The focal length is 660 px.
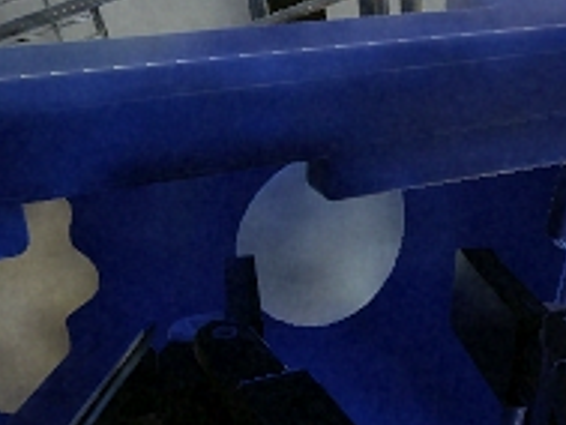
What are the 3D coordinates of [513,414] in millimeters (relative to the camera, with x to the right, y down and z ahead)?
(61, 55, 179)

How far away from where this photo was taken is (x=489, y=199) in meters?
0.176

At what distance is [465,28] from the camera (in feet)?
0.200

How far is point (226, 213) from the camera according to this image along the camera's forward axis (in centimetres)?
20.3

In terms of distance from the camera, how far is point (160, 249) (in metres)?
0.197

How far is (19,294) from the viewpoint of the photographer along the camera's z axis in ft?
0.498

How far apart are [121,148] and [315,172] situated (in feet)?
0.057

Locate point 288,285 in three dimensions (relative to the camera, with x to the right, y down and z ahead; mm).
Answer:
(1, 20, 176)

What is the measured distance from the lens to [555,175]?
161 mm

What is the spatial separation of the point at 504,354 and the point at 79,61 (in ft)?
0.375

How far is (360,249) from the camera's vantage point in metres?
0.174

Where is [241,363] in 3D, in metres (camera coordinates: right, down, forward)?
(-0.007, 0.026, 0.108)

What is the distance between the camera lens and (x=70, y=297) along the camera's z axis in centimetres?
16.4

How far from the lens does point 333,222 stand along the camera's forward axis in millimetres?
172

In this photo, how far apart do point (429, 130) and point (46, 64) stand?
0.030 metres
